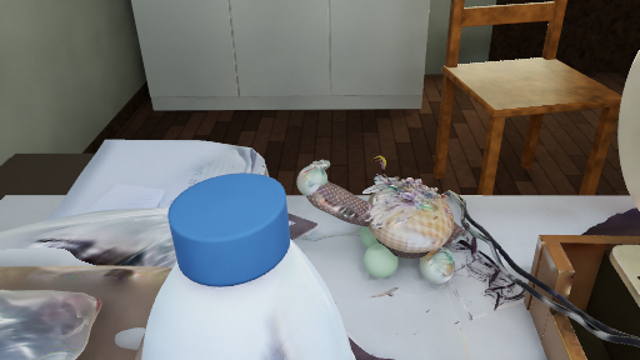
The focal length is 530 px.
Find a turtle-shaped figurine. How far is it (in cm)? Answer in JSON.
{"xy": [426, 220], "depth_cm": 44.8}
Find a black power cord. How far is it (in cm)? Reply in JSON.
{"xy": [488, 238], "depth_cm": 46.6}
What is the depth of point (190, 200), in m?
0.168
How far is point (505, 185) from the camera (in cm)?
199.6
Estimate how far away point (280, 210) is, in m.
0.162
